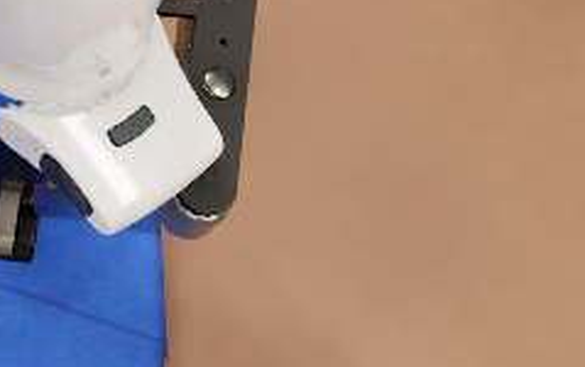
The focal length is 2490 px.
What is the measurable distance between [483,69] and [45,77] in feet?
1.293

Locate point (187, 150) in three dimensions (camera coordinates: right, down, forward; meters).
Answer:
(-0.043, -0.014, 1.033)

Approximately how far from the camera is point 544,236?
1297 mm

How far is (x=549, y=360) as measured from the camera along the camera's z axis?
4.175ft

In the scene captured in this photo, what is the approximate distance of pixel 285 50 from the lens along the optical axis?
1.308 m

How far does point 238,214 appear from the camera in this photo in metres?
1.270

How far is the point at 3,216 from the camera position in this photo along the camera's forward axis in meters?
1.127

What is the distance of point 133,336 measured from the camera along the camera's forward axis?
123.1cm

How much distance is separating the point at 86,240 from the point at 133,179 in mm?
225

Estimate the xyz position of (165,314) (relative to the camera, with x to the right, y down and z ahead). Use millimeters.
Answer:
(-63, 65, 1240)

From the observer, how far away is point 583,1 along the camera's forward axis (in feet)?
4.431

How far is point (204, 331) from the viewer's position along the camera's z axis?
1.245 meters

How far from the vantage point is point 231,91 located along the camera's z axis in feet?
3.538

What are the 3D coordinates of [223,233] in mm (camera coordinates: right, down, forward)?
(-35, 25, 1265)
